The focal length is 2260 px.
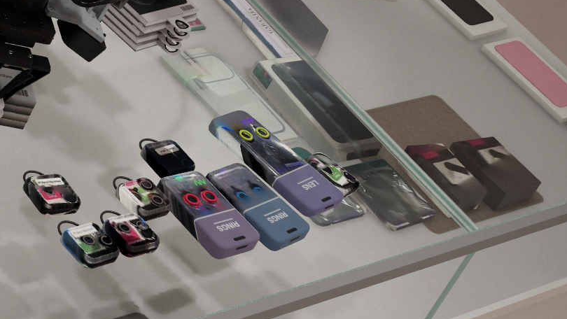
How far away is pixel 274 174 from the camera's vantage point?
2.368m

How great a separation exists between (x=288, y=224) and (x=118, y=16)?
32.8 cm

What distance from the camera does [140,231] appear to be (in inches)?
86.23

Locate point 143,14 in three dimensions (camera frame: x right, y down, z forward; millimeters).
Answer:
(-152, -157, 2443)

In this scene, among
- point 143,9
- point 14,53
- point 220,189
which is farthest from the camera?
point 143,9

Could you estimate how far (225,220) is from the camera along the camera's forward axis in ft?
7.408

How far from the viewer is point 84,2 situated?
84.30 inches

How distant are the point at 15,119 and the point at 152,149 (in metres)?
0.151

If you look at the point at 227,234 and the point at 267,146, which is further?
the point at 267,146

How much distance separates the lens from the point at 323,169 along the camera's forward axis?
2.421 meters

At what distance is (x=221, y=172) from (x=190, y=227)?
0.336 ft

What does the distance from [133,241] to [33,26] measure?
0.228m

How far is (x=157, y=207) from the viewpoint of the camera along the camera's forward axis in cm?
223.4

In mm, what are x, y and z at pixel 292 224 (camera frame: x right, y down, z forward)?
(9, 67, 2307)

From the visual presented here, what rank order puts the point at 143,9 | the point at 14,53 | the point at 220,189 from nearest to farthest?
1. the point at 14,53
2. the point at 220,189
3. the point at 143,9

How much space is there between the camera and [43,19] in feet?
7.193

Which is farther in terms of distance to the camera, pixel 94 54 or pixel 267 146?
pixel 267 146

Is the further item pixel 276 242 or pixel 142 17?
pixel 142 17

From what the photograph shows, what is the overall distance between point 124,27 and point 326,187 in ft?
0.937

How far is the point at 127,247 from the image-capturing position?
85.14 inches

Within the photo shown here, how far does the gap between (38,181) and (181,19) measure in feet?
1.203

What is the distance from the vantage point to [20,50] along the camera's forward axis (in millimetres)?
2172

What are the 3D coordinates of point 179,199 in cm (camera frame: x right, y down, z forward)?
(-10.3, 4.0, 224.9)
